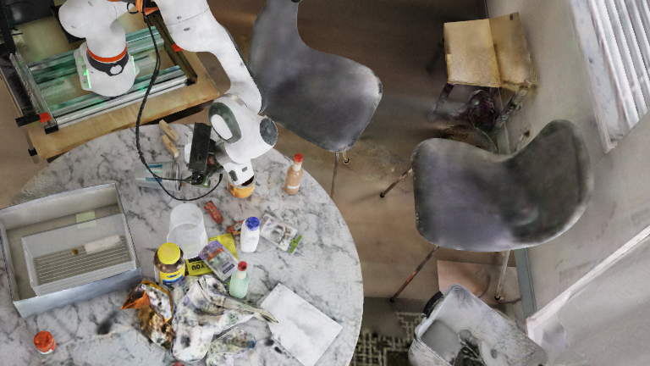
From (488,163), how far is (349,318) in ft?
3.49

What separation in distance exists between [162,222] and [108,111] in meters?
0.45

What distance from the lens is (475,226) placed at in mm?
2440

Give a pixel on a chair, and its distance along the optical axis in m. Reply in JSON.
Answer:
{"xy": [470, 185], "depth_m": 2.549}

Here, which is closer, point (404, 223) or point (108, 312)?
point (108, 312)

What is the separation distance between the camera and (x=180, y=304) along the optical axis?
5.636 ft

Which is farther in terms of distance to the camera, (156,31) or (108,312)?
(156,31)

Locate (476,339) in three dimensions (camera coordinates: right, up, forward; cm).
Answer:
(60.4, -62.1, 261.4)

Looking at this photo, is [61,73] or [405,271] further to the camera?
[405,271]

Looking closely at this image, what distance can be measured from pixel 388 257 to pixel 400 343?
0.38 m

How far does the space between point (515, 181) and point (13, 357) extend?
1.83 m

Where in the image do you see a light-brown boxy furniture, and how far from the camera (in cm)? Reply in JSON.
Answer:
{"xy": [493, 41], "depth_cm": 315.0}

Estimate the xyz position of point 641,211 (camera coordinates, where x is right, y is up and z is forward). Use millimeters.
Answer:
(1012, -91, 2105)

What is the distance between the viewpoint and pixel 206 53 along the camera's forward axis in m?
3.22

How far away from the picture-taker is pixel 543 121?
282.8cm

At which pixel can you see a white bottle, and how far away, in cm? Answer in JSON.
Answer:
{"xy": [249, 240], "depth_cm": 181.5}

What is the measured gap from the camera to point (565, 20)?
2.73 m

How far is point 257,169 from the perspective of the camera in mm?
2050

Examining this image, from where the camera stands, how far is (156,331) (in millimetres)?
1706

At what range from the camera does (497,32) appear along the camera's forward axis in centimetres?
316.3
